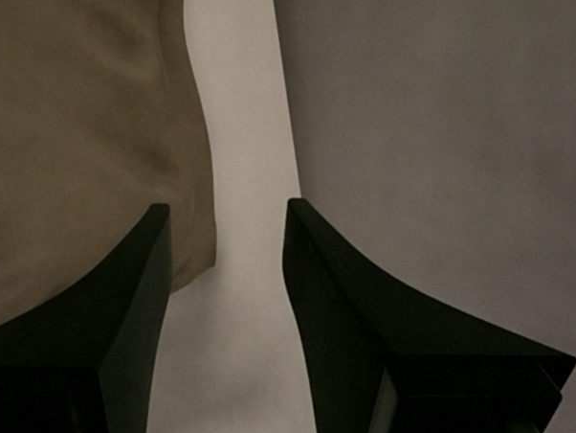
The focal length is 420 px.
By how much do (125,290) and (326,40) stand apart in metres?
0.146

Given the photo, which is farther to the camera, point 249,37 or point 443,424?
point 249,37

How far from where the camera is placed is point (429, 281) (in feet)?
0.628

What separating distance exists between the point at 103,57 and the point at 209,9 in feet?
0.174

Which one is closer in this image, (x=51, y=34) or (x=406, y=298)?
(x=406, y=298)

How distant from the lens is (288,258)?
11.7 cm

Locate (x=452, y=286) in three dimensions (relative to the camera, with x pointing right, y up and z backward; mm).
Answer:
(62, -26, -183)

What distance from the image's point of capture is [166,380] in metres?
0.203

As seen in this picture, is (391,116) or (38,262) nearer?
(38,262)

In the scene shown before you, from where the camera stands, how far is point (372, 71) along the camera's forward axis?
0.168m

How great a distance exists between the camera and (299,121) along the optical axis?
214mm

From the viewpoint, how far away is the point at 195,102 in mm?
164

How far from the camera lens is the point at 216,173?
184 mm

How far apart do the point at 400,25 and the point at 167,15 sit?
84mm

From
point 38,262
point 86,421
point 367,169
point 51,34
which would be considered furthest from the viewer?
point 367,169

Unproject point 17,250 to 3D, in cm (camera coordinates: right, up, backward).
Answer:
(-9.3, -1.2, -13.3)

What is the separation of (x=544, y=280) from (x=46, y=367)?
0.150 m

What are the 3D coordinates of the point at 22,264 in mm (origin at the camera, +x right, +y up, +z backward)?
(-93, -17, -135)

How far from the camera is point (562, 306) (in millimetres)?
152

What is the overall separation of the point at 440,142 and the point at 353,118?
40 millimetres

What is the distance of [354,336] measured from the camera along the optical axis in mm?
70

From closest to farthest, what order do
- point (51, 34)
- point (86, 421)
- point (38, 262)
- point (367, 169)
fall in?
point (86, 421) → point (51, 34) → point (38, 262) → point (367, 169)
